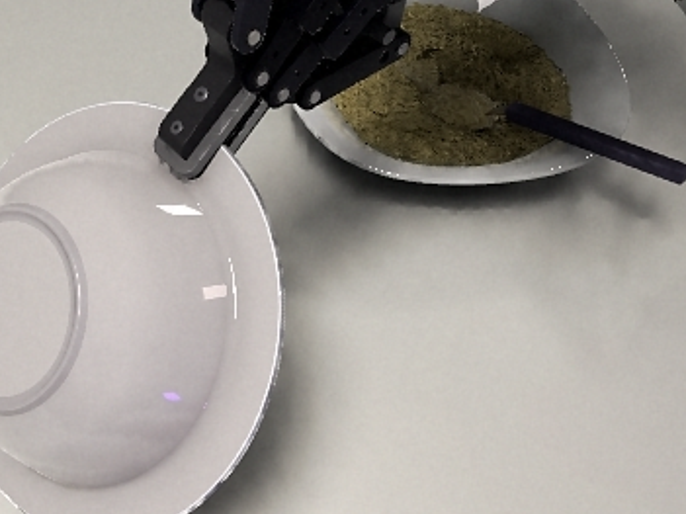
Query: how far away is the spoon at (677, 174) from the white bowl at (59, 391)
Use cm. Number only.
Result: 35.0
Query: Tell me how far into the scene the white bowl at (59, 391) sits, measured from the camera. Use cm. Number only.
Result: 26.3
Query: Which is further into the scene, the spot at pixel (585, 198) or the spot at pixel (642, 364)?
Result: spot at pixel (585, 198)
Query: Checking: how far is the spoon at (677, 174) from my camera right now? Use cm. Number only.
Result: 47.3
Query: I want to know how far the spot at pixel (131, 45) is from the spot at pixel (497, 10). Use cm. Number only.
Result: 25.1
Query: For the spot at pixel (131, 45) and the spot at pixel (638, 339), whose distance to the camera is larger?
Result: spot at pixel (131, 45)
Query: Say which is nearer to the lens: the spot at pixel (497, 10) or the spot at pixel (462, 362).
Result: spot at pixel (462, 362)
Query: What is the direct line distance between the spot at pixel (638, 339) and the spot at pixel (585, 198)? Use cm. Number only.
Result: 10.2
